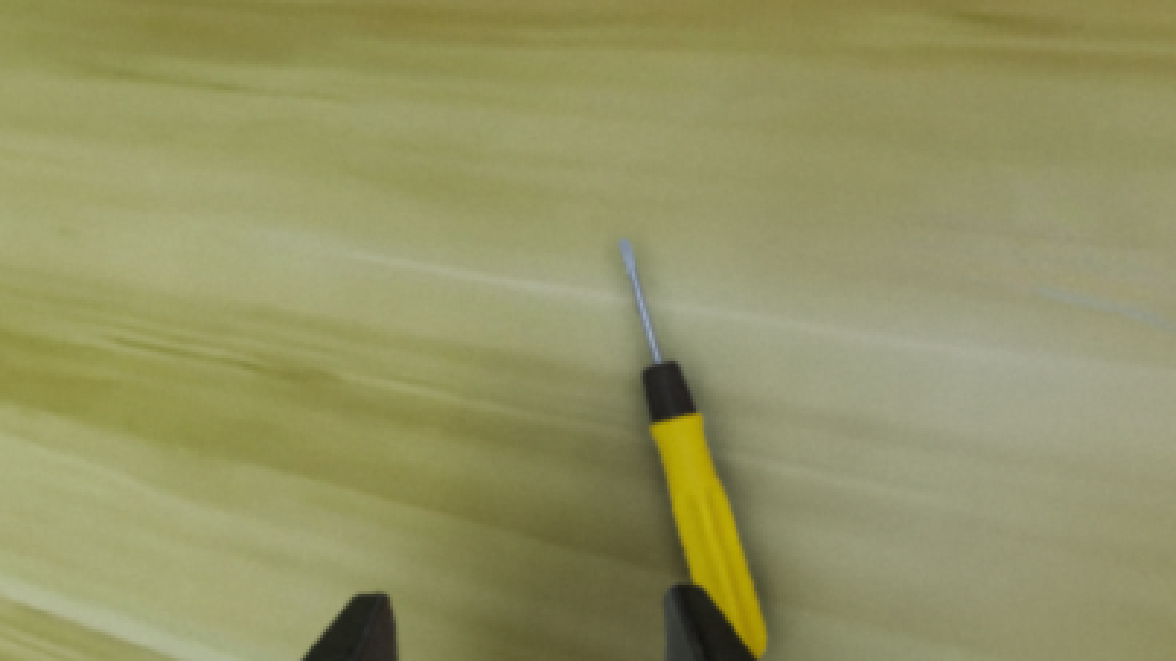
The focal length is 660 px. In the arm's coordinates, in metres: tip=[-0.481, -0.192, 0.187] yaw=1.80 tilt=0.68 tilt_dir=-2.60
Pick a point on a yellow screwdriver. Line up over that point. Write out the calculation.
Yellow screwdriver: at (694, 493)
Going straight down, the gripper lands at: (629, 505)
Error right in the image ≈ 0.022 m
Error up in the image ≈ 0.006 m
Image right, in the arm's axes = (cos(yaw), sin(yaw)) = (cos(1.80), sin(1.80)) = (-0.227, 0.974)
Image up, in the arm's axes = (-sin(yaw), cos(yaw)) = (-0.974, -0.227)
Move = error right × image right + error up × image up = 0.022 × (-0.227, 0.974) + 0.006 × (-0.974, -0.227) = (-0.011, 0.020) m
Target = tip + move = (-0.481, -0.192) + (-0.011, 0.020) = (-0.492, -0.172) m
Length of the move = √((-0.011)² + 0.020²) = 0.023 m
Lined up before moving (within 0.02 m)? 0.023 ≥ 0.02, so no
